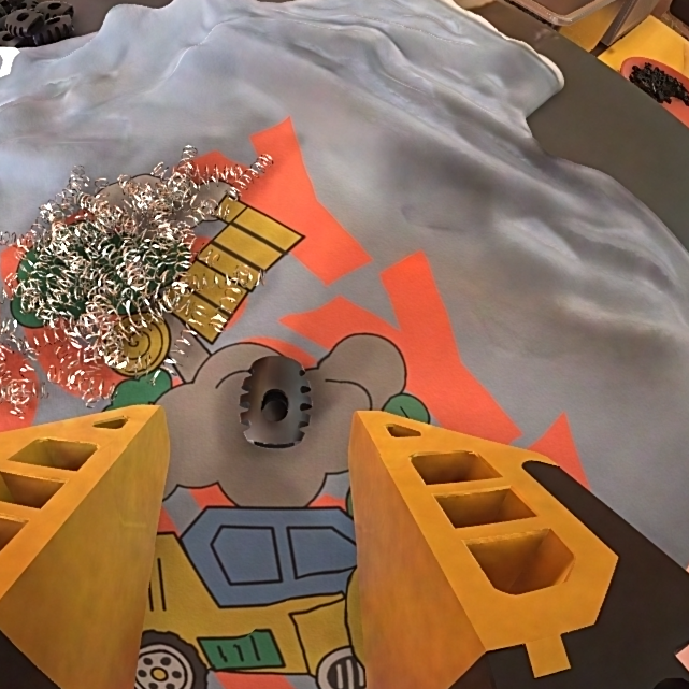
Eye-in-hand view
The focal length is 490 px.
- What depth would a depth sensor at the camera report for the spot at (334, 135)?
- approximately 151 mm
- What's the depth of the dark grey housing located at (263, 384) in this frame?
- approximately 110 mm
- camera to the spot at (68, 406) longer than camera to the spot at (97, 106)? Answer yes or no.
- no
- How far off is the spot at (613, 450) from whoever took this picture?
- approximately 123 mm
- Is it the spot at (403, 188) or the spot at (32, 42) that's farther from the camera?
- the spot at (32, 42)
